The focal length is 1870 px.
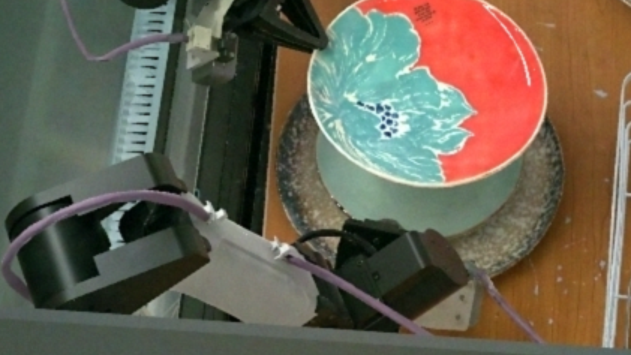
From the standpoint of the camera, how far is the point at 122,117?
1832 mm

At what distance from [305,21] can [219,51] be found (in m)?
0.114

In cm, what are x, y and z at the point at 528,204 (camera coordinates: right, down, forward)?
(20.1, 2.5, 176.0)

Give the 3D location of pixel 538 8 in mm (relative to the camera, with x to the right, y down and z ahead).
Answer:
(226, -172, 1893)

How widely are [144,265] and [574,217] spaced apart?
0.612 m

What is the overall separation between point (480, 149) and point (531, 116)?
56mm

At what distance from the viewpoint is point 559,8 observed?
6.209ft

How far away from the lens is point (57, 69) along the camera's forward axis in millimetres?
1867

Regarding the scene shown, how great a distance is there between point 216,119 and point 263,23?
0.208m

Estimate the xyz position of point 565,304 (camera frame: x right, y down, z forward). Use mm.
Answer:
(231, 117, 1713)

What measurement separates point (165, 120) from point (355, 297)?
0.398 metres

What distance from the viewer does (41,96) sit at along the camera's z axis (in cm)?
185.0

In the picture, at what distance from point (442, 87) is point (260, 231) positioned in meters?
0.230

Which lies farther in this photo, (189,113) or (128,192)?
(189,113)

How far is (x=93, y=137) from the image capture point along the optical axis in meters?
1.824

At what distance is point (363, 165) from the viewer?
1.625 metres

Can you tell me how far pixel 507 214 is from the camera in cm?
175.5

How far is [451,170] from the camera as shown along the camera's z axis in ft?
5.376

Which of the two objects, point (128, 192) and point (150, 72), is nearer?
point (128, 192)

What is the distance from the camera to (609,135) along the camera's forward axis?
1.810m
